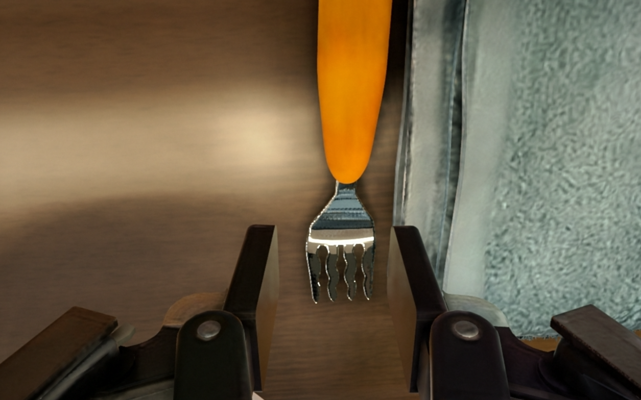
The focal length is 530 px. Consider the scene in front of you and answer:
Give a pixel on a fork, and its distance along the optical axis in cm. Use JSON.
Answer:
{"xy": [357, 102], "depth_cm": 16.0}

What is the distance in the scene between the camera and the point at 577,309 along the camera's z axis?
0.093 m

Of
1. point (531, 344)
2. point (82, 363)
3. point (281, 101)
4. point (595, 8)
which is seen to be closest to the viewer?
point (82, 363)

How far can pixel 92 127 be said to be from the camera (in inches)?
6.89

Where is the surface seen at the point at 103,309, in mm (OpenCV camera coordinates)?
(-86, 44, 209)

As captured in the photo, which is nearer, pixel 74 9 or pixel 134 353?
pixel 134 353

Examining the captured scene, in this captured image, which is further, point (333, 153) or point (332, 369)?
point (332, 369)

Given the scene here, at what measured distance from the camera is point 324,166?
0.610 ft

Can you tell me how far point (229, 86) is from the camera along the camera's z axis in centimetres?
17.1

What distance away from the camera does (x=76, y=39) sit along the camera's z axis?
6.38 inches

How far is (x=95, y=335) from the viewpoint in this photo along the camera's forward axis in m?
0.087

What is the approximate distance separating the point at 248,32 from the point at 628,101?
0.117m

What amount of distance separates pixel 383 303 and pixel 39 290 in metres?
0.135

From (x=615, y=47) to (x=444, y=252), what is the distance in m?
0.081

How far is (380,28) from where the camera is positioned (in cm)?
15.1

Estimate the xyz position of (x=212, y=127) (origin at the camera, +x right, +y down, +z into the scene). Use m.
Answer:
(-0.036, -0.024, 0.177)

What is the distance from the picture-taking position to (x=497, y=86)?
5.81 inches

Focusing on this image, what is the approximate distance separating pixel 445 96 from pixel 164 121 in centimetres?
9.1
